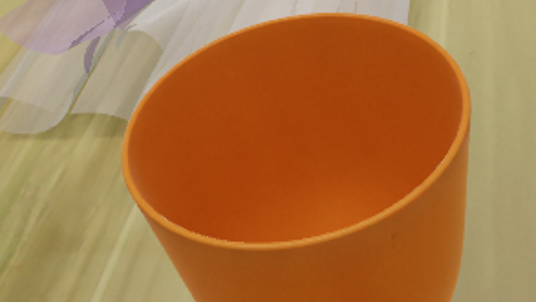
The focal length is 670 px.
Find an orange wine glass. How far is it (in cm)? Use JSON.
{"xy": [343, 224], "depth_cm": 23.1}
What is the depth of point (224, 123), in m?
0.198
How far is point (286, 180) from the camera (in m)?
0.222
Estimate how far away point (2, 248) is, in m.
0.390
